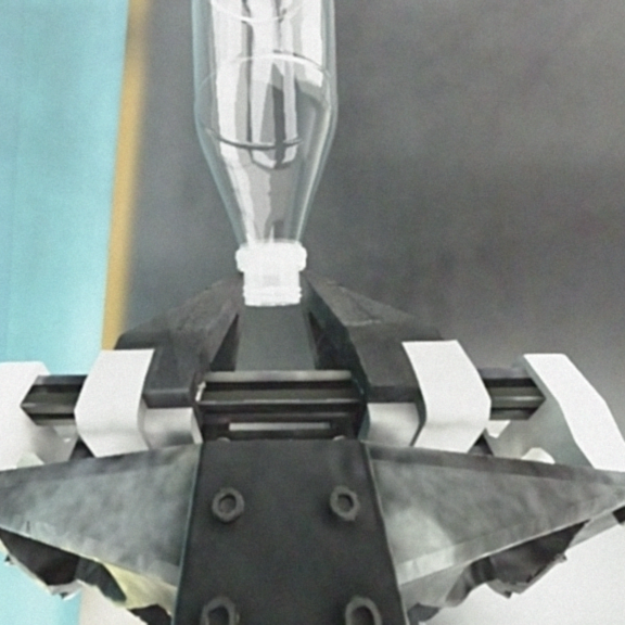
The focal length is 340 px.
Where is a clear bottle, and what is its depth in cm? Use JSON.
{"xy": [275, 107], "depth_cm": 12.9}
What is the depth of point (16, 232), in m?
0.239
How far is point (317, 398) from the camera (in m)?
0.085
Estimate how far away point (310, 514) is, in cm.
4.7
